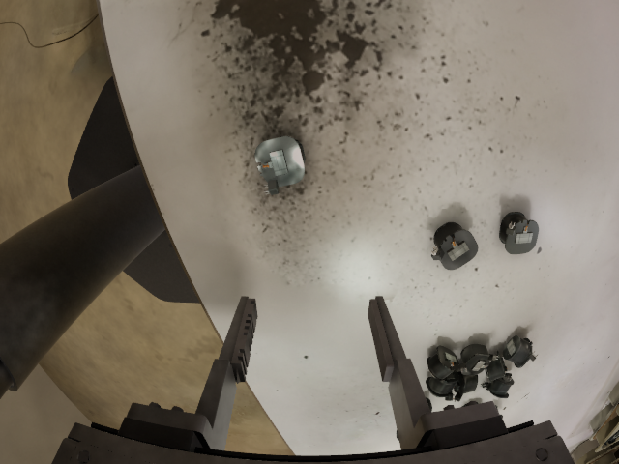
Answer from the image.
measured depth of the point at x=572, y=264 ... 25 cm
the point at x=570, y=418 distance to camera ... 39 cm
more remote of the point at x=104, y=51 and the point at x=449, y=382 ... the point at x=104, y=51
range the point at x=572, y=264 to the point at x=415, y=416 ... 30 cm
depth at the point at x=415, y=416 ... 9 cm
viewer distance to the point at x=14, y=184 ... 116 cm
